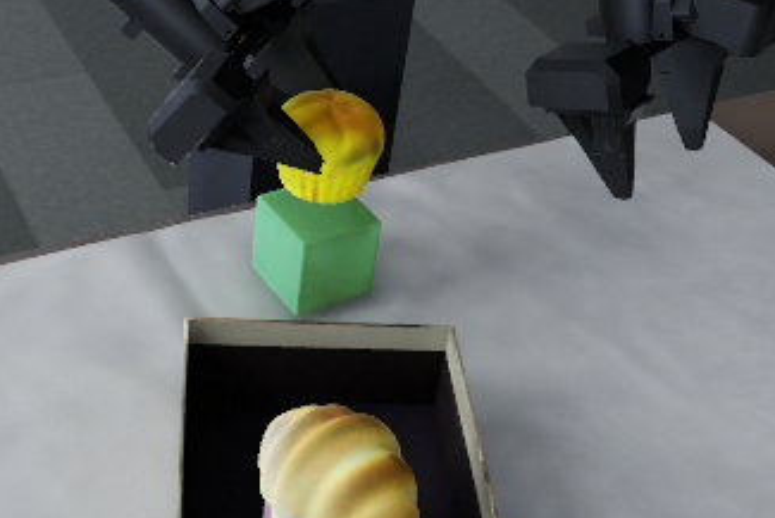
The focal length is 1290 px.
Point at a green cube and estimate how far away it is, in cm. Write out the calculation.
Position in the image: (327, 273)
Opposite edges: (253, 246), (374, 263)
Apparent size = sqrt((374 - 253)**2 + (263 - 246)**2) = 122 px
True size ~ 8.2 cm
Distance from the camera = focal length * true size / apparent size = 1290 * 8.2 / 122 = 86.7 cm
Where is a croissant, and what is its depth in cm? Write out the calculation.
Position in the image: (354, 502)
Opposite edges: (259, 491), (416, 491)
Apparent size = 416 - 259 = 157 px
True size ~ 7.7 cm
Distance from the camera = focal length * true size / apparent size = 1290 * 7.7 / 157 = 63.3 cm
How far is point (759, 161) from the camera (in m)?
1.035
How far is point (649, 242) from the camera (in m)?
0.938
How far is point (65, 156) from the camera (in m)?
2.325
